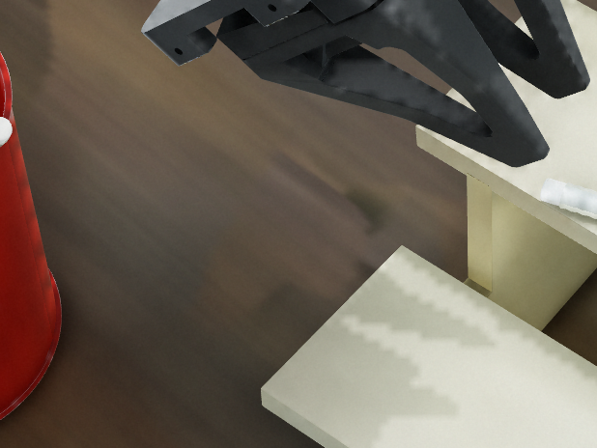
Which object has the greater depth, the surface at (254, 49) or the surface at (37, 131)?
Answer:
I think the surface at (37, 131).
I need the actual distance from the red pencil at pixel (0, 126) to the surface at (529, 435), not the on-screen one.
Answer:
It's about 185 mm.
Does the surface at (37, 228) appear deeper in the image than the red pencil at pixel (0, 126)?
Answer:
Yes
